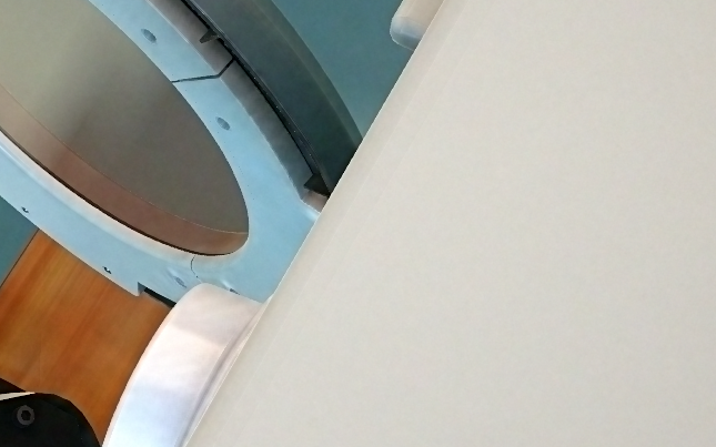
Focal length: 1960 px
From the lens, the point at (498, 143) is about 28.2 cm away.
The camera is separated from the point at (122, 285) by 68.2 cm.
The z-distance from the camera to the point at (270, 119) is 51.4 cm.
The point at (595, 199) appears at a camera distance of 27.9 cm.
